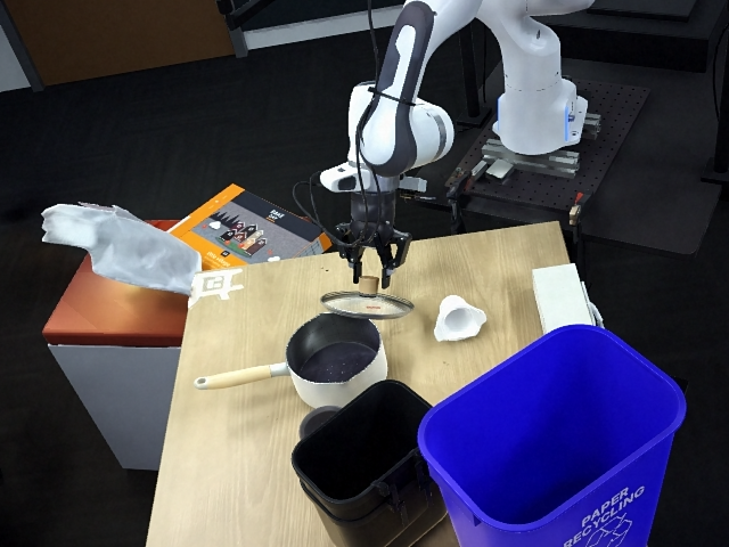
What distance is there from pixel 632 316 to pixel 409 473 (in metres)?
1.52

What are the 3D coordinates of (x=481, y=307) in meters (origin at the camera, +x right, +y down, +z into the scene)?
(0.209, 0.060, 1.609)

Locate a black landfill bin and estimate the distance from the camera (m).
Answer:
(436, 497), 1.249 m

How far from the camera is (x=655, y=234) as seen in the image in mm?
1700

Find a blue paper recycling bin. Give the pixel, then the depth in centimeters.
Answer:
[493, 455], 118.4 centimeters

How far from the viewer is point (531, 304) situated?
159.1 cm

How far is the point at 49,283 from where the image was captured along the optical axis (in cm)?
307.7

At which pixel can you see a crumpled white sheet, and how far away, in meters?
[158,252], 1.915 meters

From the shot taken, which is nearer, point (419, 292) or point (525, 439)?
point (525, 439)

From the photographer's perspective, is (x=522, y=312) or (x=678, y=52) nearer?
(x=522, y=312)

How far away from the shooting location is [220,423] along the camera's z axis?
1.52 metres

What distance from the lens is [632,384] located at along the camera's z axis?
1.11 metres

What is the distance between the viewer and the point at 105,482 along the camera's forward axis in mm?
2412

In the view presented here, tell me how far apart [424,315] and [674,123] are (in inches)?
29.88

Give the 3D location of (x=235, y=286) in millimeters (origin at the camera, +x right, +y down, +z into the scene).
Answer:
(-254, 26, 1764)

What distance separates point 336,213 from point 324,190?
0.15m

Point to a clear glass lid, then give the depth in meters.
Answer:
(368,308), 1.527 meters

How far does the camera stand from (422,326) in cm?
159.9

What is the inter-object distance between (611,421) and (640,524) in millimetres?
138

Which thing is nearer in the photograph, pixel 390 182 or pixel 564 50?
pixel 390 182

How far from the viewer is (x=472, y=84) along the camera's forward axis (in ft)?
6.58
